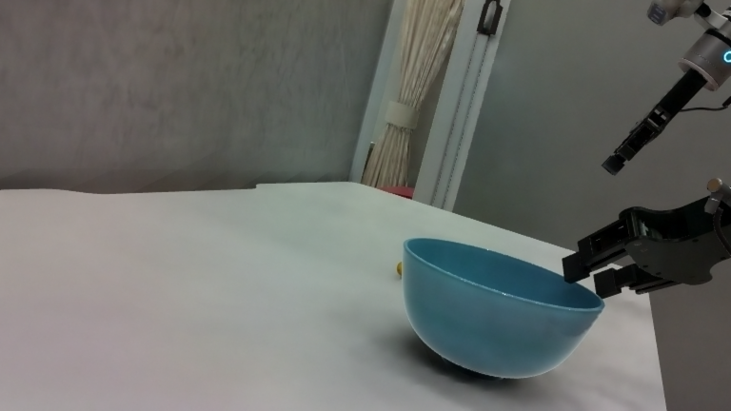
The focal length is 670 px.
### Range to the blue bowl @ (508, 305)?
41.2 centimeters.

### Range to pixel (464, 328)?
42.7 centimeters.

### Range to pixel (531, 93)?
199.5 centimeters.

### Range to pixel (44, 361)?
33.4 centimeters.

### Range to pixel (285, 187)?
108.6 centimeters.

